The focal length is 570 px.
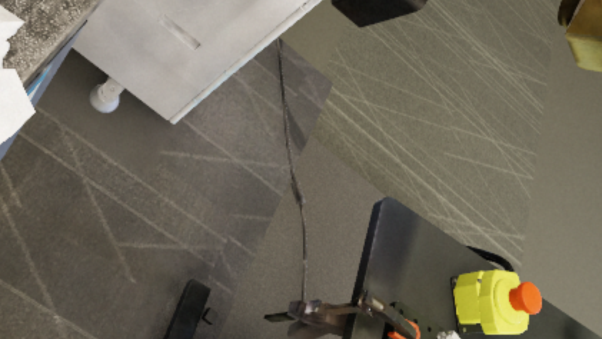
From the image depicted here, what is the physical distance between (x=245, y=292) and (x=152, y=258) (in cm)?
28.0

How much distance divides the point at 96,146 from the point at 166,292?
1.348 feet

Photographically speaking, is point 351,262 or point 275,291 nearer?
point 275,291

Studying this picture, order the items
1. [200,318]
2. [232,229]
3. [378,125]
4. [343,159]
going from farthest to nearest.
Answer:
1. [378,125]
2. [343,159]
3. [232,229]
4. [200,318]

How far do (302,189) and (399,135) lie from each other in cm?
54.3

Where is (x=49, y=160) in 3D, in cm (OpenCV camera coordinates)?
(-61.1, -2.0, 135.2)

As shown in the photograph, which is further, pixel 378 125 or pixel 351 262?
pixel 378 125

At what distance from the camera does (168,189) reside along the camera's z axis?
59.79 inches

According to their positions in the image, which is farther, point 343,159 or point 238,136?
point 343,159

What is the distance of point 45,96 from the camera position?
4.559 ft

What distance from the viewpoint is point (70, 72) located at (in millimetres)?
1449

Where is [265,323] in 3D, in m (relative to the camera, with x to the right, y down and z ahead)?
(-0.098, 0.418, 1.576)

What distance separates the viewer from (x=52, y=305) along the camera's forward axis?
1267 mm

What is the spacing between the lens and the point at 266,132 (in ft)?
5.823

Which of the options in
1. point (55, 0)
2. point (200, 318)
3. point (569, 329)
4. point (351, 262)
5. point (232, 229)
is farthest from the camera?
point (351, 262)

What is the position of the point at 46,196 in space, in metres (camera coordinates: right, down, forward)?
(-0.604, 0.065, 1.324)

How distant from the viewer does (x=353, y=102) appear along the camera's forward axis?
205.8cm

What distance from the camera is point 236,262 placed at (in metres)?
1.579

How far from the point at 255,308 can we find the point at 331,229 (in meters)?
0.374

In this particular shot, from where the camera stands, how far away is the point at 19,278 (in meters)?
1.241

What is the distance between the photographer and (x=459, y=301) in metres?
0.816

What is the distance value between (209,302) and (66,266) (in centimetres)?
37.9

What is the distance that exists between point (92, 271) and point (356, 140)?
1017 millimetres
